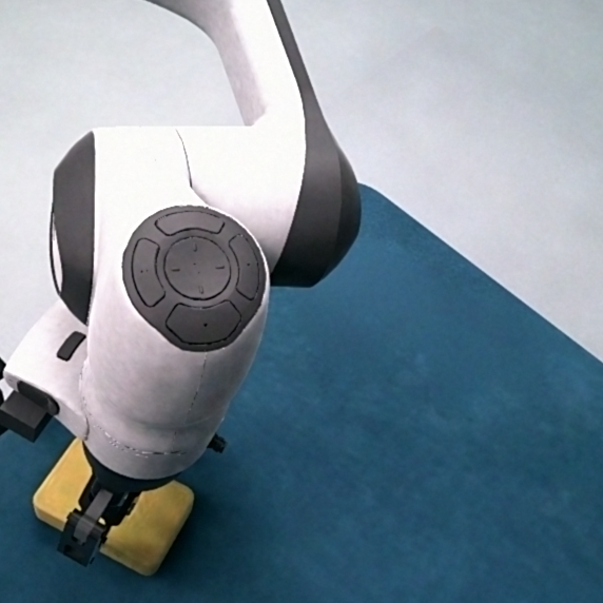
How far into the scene is the spot at pixel (472, 330), counting from the camera?
About 88.1cm
Camera-to-spot at pixel (458, 387) range?
About 84.0cm
The spot at pixel (294, 242) is how far from the camera?
About 48.5cm
Could you estimate how far the spot at pixel (455, 519) is from the camera?
About 76.3cm
For the log: distance between the spot at pixel (458, 387) and the spot at pixel (275, 556)?
About 25.0cm
Tell me the distance from the viewpoint to the spot at pixel (275, 556).
About 71.7cm
Give me the direct distance from the spot at pixel (455, 519) to the spot at pixel (472, 330).
About 20.5cm
